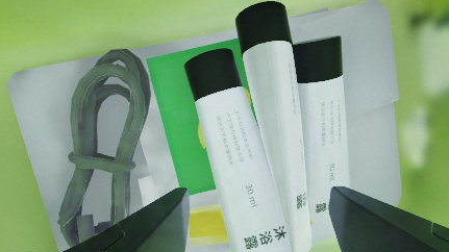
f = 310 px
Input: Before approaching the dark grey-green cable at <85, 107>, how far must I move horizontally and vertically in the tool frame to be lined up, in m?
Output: left 0.08 m; up 0.02 m
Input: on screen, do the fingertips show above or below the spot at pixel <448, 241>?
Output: above
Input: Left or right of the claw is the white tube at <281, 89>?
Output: right
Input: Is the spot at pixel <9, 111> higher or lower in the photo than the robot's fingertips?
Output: higher
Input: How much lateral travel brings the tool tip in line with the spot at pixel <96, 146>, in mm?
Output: left 83 mm
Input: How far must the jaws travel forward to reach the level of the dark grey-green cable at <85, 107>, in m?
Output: approximately 0.05 m
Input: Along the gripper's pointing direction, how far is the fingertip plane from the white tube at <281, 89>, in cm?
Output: approximately 4 cm
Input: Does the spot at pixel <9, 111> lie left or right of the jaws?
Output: left
